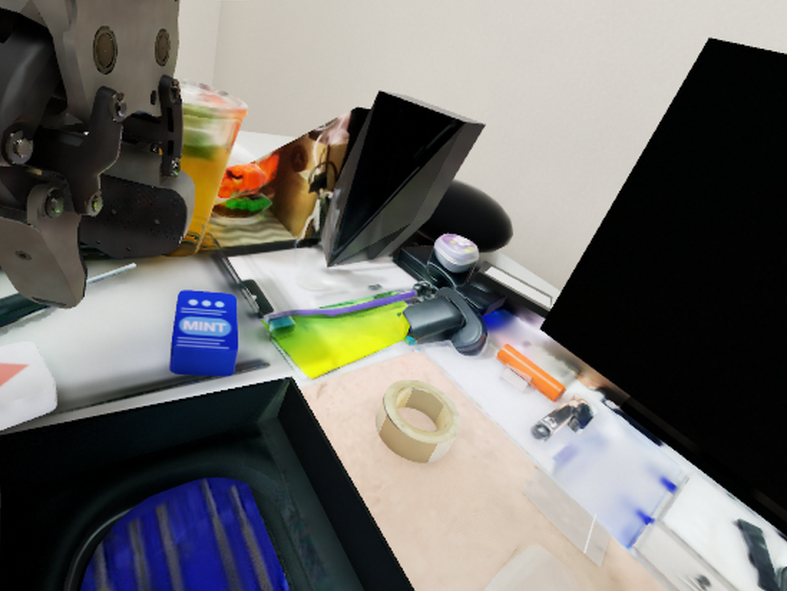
Which is closest to the camera between the masking tape roll and the black open box at (39, 530)? Reply in plain English.
I'd say the black open box.
How much is the width of the masking tape roll? Measure in mm. Reply in plain English.
It's about 55 millimeters across.
Not the pixel distance, the real one: how far is the black open box at (39, 530) from the masking tape roll at (389, 428)? Measure in mm. Reply in plain English.
Approximately 183 millimeters.
